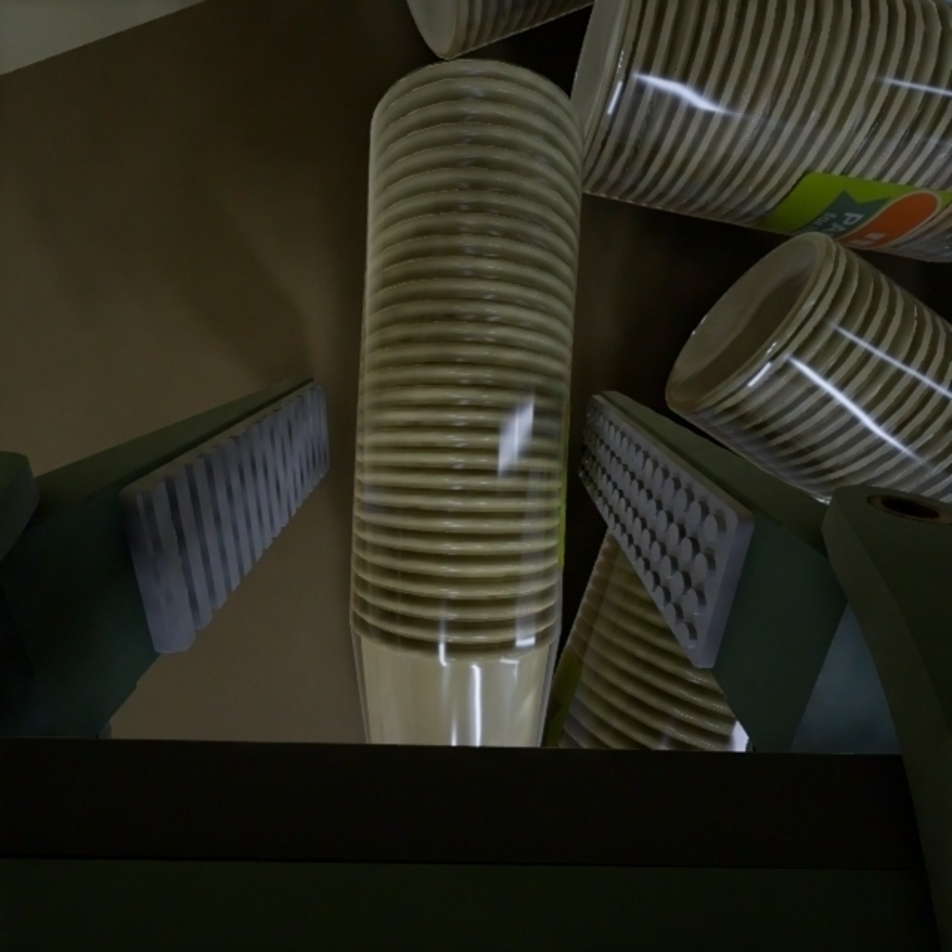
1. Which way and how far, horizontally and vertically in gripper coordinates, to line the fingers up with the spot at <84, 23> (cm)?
left: 10 cm, then up: 10 cm
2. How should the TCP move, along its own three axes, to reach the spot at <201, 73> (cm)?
left: 7 cm, then up: 9 cm, then forward: 5 cm
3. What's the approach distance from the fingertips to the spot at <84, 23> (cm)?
roughly 5 cm
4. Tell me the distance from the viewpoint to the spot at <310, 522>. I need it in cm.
roughly 14 cm
